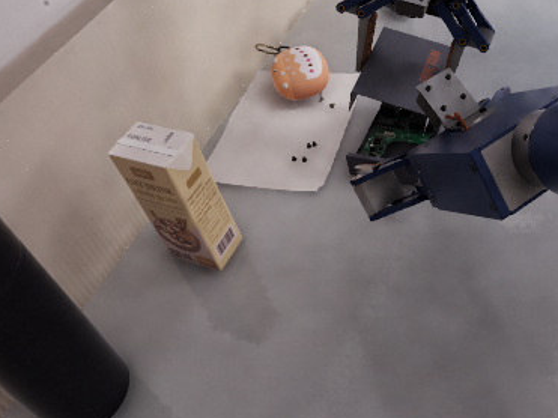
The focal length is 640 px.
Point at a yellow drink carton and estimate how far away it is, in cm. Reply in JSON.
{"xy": [178, 169], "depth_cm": 46.8}
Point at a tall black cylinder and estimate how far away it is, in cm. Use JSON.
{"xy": [53, 334], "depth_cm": 39.9}
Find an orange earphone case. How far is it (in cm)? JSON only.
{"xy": [310, 78], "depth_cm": 67.1}
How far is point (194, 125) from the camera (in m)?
0.68
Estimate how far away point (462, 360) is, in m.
0.46
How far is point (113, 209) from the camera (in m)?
0.58
